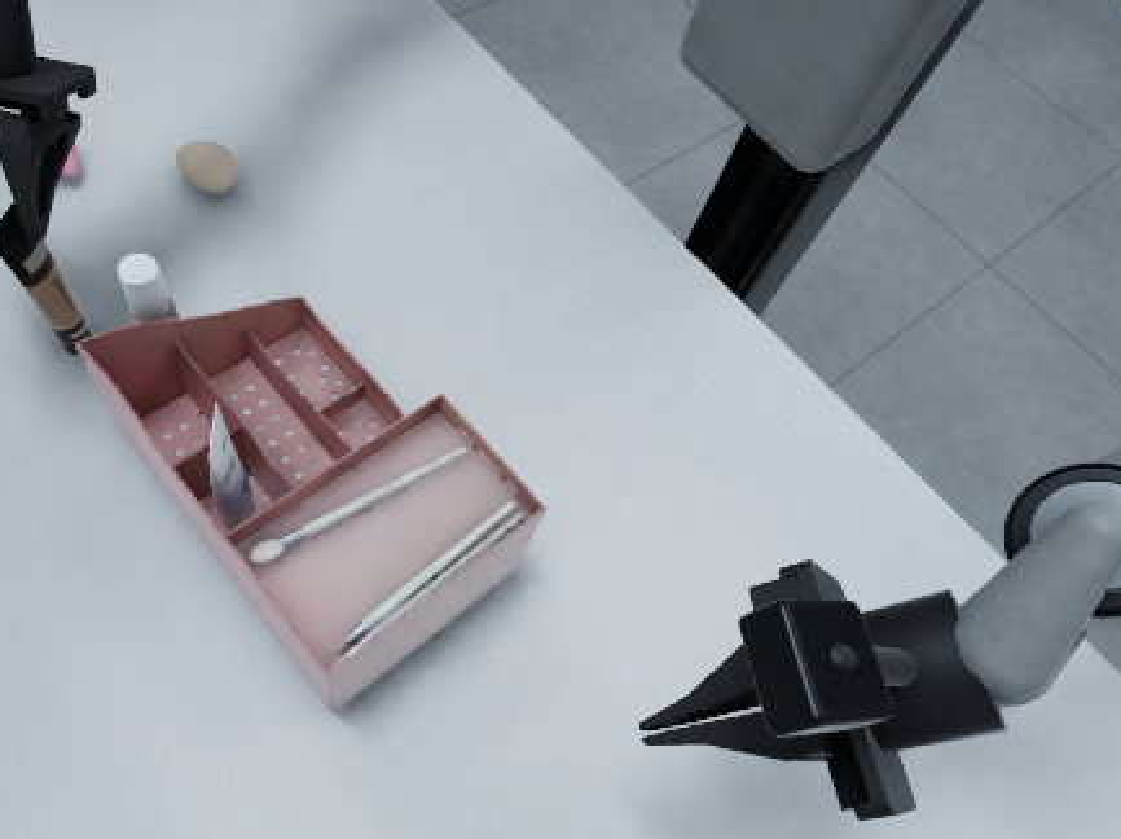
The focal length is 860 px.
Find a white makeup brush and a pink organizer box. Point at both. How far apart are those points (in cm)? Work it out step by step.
White makeup brush: pixel (265, 547), depth ≈ 48.8 cm
Pink organizer box: pixel (340, 565), depth ≈ 49.8 cm
Gap across the image ≈ 4.3 cm
Depth gap = 49.8 − 48.8 = 1.0 cm
Total distance = √(gap across the image² + depth gap²) = √(4.3² + 1.0²) = 4.4 cm
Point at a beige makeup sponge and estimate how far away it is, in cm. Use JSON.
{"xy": [195, 159], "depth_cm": 69.0}
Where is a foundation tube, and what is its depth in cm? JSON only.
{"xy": [42, 265], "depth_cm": 55.6}
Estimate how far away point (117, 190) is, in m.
0.710
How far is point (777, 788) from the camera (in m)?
0.569
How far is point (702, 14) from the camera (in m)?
0.681
